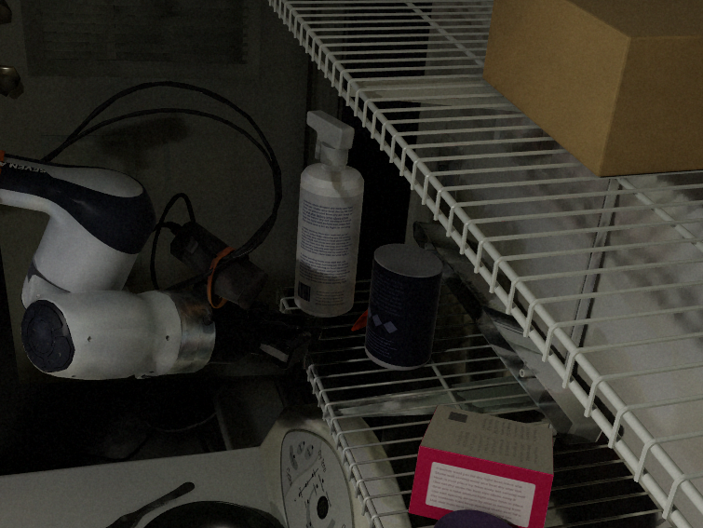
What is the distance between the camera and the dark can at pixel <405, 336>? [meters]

about 1.11 m

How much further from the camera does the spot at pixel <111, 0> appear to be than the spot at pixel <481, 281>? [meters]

about 0.85 m

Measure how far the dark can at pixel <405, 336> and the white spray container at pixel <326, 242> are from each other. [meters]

about 0.16 m

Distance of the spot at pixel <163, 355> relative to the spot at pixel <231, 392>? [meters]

about 1.83 m

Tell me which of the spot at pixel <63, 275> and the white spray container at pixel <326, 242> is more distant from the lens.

the white spray container at pixel <326, 242>

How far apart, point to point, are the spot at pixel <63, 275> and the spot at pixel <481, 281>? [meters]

about 0.57 m

